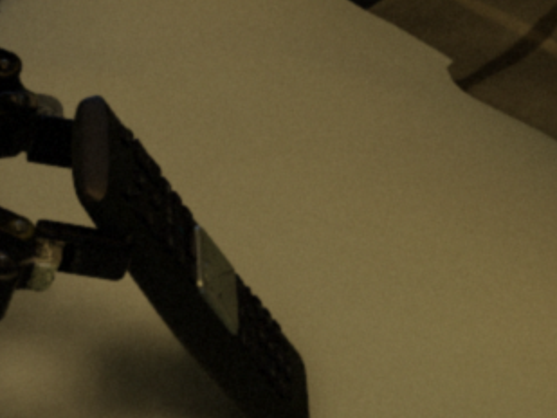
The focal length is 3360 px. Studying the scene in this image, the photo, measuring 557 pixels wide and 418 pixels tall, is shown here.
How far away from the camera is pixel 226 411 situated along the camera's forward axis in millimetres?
1360

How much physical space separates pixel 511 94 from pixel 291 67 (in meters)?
0.11

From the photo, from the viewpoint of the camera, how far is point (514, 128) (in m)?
1.58

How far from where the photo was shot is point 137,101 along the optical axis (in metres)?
1.51

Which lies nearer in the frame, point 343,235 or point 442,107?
point 343,235

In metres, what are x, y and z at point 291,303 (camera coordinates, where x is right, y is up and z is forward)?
(0.005, -0.040, 1.404)

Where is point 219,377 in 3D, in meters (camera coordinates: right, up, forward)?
(-0.023, -0.066, 1.312)

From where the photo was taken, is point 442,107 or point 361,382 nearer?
point 361,382

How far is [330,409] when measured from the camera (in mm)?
1373

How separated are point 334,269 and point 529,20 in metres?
0.27

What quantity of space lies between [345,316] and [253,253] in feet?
0.16

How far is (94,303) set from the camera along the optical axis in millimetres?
1396

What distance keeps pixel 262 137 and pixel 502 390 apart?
0.17m

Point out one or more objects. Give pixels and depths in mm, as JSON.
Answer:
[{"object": "black remote control", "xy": [191, 258], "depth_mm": 1280}]

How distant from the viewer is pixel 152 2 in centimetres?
158.8

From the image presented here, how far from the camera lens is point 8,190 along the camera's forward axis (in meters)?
1.46

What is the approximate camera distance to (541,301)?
1445 millimetres
